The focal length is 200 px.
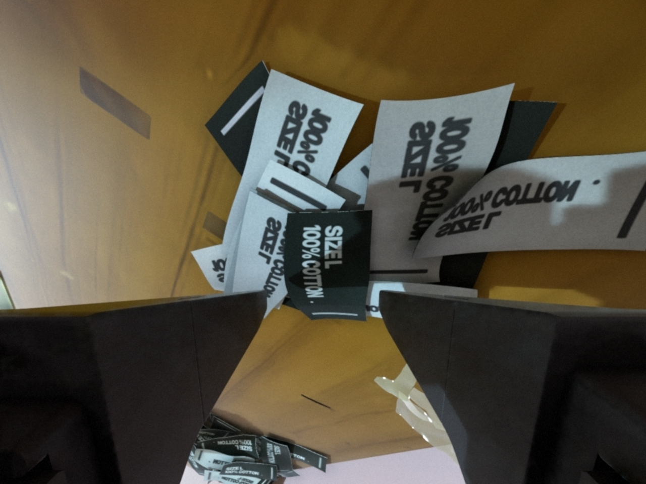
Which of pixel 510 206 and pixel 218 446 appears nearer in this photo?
pixel 510 206

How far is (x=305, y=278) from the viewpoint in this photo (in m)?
0.111

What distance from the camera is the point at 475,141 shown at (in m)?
0.076

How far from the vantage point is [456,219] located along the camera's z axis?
0.090 meters

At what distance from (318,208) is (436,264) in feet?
0.232

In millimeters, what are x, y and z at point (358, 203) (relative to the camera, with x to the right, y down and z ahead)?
(18, -19, 99)

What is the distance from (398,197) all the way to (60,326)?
10.2 cm

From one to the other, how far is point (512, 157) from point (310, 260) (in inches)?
3.84

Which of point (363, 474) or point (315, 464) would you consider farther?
point (315, 464)

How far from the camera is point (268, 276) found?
0.379 ft

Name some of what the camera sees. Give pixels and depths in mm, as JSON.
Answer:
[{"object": "black tag", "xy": [329, 248], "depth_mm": 100}]

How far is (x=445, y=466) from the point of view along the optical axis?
0.684 feet

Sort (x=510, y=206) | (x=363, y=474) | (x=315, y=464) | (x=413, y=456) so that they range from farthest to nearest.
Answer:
(x=315, y=464) → (x=363, y=474) → (x=413, y=456) → (x=510, y=206)

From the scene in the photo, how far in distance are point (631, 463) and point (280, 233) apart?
0.338 ft

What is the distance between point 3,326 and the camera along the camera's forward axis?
0.031 meters

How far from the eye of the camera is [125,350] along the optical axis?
0.036 meters

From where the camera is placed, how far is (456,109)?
0.238 ft

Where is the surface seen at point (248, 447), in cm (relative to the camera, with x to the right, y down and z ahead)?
(-11.8, 32.8, 31.5)
